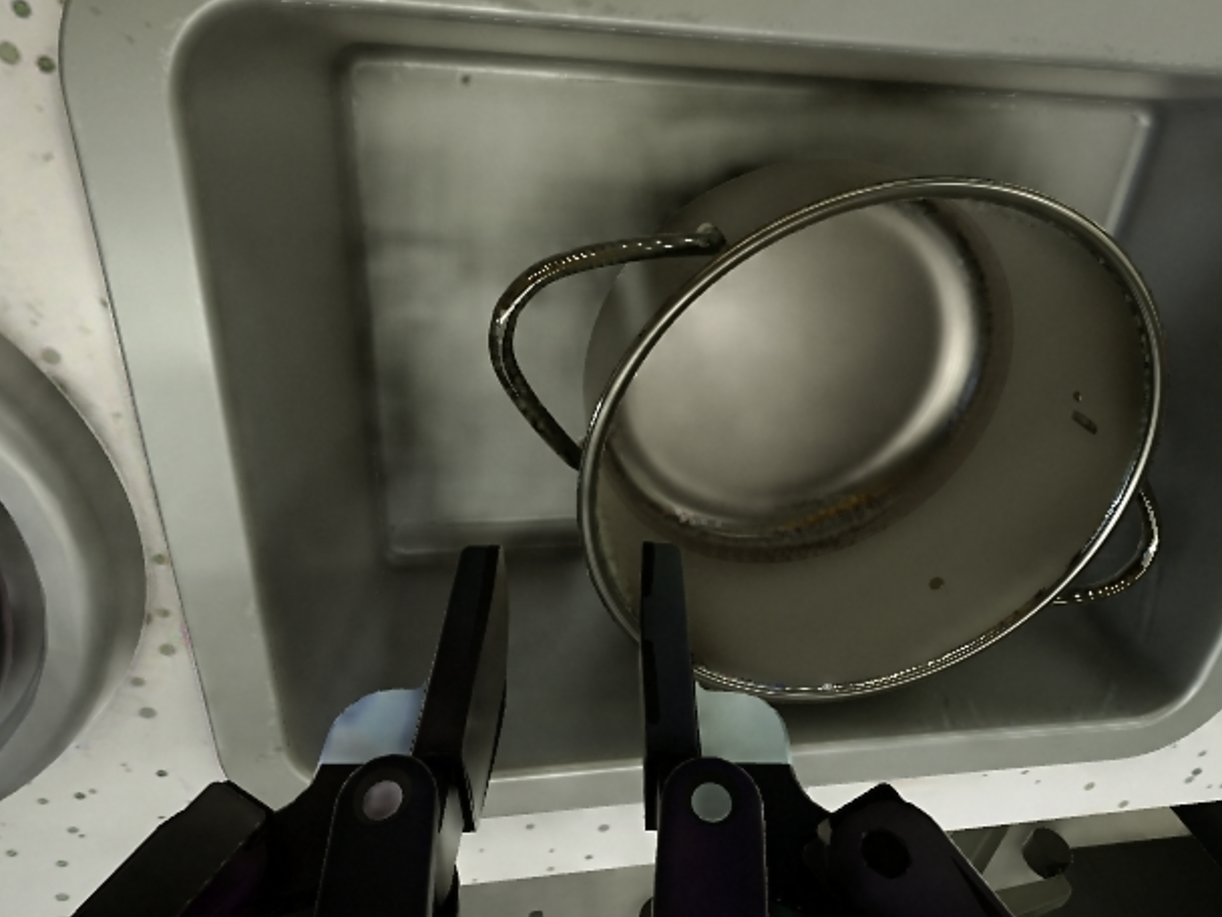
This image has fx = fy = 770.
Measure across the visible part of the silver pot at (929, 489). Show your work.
True span ≈ 12.6 cm
Opposite edges: (579, 534), (1151, 293)
Apparent span = √((1151 − 579)² + (534 − 293)²) = 621 px
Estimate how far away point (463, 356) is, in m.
0.204
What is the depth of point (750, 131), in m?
0.190
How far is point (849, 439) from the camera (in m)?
0.233
